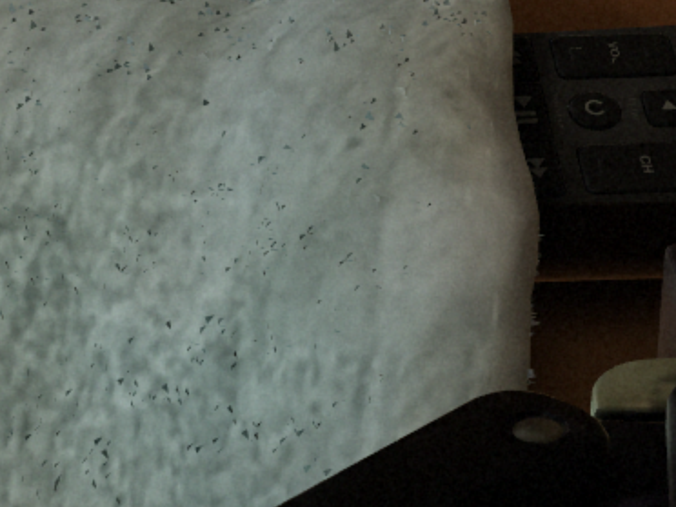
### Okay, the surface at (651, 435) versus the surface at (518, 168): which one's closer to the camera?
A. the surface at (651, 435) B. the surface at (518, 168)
A. the surface at (651, 435)

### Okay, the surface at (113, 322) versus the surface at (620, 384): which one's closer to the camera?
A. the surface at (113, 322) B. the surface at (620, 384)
B. the surface at (620, 384)

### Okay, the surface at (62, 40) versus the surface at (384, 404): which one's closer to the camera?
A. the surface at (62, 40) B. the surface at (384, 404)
B. the surface at (384, 404)

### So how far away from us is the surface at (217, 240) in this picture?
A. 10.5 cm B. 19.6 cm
B. 19.6 cm

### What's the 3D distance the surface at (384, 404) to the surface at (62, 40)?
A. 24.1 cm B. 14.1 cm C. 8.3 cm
C. 8.3 cm

